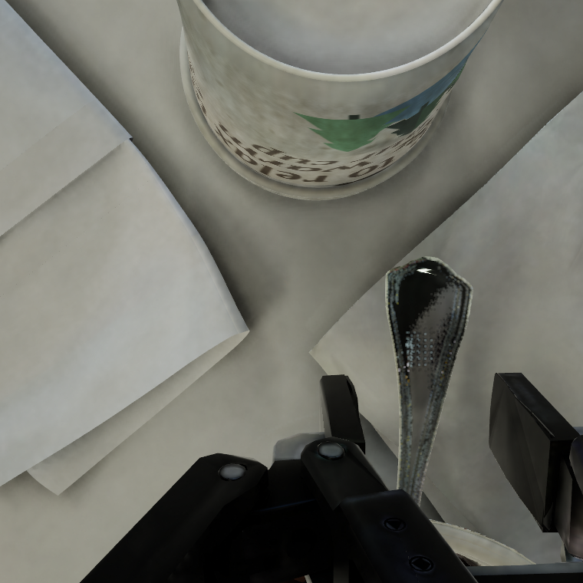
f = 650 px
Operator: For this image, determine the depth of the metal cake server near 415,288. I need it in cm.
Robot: 14.6 cm.
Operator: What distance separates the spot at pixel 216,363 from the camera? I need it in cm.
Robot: 24.8 cm.
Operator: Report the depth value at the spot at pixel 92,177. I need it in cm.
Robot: 22.8 cm.
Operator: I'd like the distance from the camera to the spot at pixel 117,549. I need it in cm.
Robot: 9.5 cm.
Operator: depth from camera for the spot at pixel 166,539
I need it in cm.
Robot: 9.7 cm.
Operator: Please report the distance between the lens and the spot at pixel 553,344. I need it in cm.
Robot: 23.1 cm.
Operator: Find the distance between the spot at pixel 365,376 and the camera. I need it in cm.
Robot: 21.4 cm.
